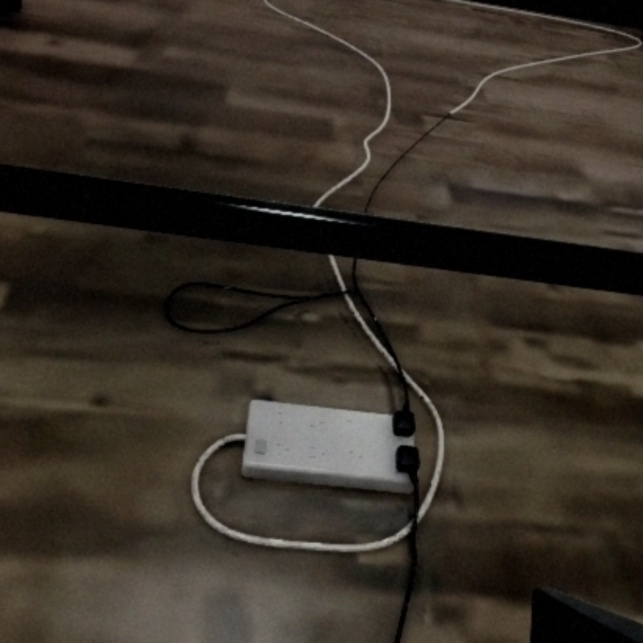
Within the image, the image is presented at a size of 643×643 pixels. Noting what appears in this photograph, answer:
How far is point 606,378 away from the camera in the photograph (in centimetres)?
93.0

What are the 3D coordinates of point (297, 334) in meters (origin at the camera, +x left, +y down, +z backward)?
(0.035, 0.017, -0.880)

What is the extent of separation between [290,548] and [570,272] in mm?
416

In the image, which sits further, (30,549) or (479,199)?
(479,199)

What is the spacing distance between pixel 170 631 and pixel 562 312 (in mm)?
742

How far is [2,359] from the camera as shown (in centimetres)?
76.5

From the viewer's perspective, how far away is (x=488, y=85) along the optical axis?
1582mm

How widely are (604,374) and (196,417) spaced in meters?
0.60

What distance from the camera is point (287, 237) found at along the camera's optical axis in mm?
412

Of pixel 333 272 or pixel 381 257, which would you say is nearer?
pixel 381 257

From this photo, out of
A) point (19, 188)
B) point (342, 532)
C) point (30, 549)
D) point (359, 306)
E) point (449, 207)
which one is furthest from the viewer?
point (449, 207)

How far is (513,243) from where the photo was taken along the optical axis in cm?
42.3

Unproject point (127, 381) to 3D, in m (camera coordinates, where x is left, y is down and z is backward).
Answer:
(0.244, 0.074, -0.776)

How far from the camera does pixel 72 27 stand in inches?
55.61

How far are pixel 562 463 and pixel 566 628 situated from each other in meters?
0.79

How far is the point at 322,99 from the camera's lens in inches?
54.15

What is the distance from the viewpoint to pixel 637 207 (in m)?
1.28
